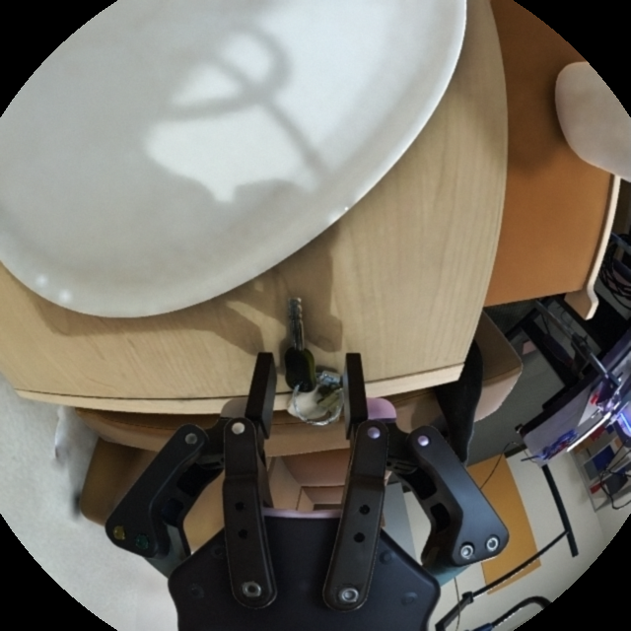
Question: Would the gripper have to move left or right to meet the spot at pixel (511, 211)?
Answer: Right.

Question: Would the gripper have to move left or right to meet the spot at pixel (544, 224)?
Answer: Right.

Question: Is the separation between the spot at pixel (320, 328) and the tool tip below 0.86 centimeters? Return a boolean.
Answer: False

